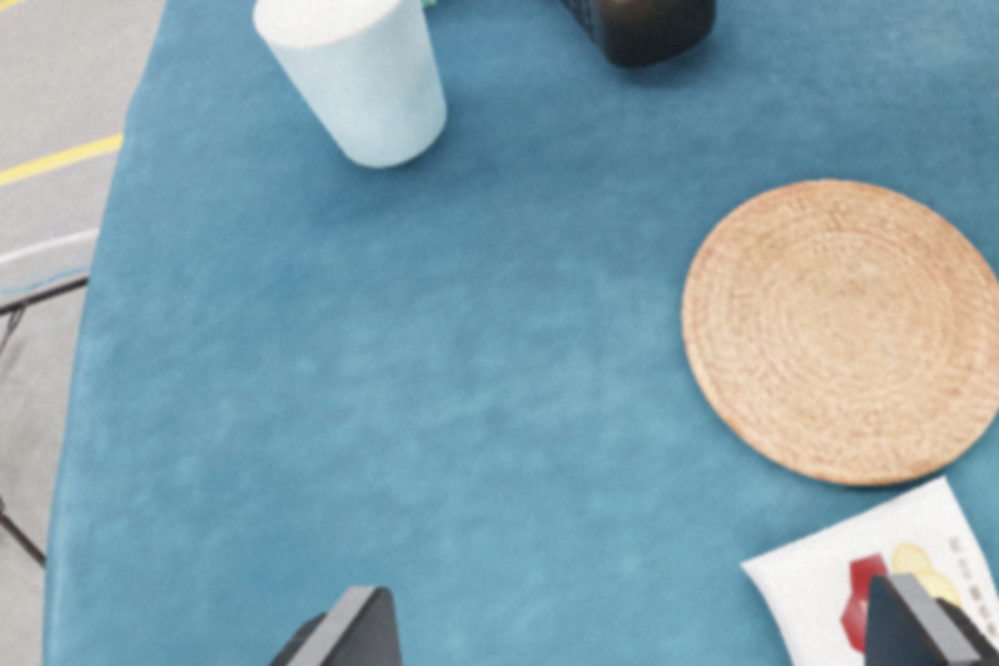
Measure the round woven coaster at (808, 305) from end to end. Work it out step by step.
True span ≈ 15.5 cm
Edge pixels: (695, 256), (998, 408)
Apparent span = √((998 - 695)² + (408 - 256)²) = 339 px
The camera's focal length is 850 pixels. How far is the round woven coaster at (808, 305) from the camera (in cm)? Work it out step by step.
Distance from the camera = focal length × true span / apparent span = 850 × 15.5 / 339 = 38.9 cm
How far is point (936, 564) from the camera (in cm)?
30.6
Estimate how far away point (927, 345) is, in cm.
36.2
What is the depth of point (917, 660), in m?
0.12
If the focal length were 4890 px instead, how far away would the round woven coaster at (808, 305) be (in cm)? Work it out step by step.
Distance from the camera = focal length × true span / apparent span = 4890 × 15.5 / 339 = 223.6 cm
